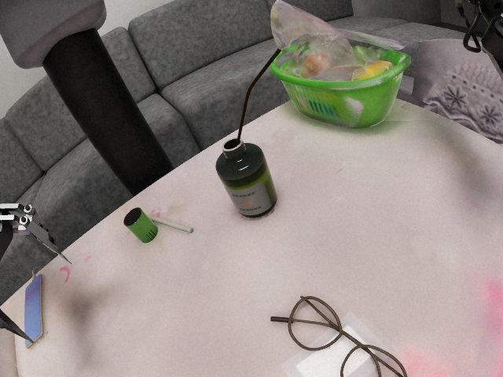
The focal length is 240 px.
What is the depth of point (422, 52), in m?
0.606
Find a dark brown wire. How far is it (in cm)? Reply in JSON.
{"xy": [242, 116], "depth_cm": 22.3}
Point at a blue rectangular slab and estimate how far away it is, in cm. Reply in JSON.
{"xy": [33, 301], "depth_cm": 29.8}
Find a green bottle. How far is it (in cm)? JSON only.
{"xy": [242, 187], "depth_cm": 26.2}
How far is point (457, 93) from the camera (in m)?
0.617
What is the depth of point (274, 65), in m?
0.415
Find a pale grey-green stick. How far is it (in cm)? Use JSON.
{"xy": [174, 224], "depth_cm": 33.3}
